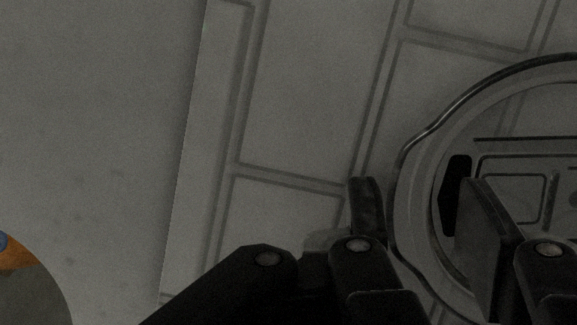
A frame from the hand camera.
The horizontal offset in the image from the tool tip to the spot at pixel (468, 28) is 1.3 centimeters to the right.
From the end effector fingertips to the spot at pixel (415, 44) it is 4.5 centimeters.
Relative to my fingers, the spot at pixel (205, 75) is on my left.
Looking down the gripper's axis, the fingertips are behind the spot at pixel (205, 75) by 1.4 centimeters.
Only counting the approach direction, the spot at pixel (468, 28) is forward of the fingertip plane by 1.4 centimeters.
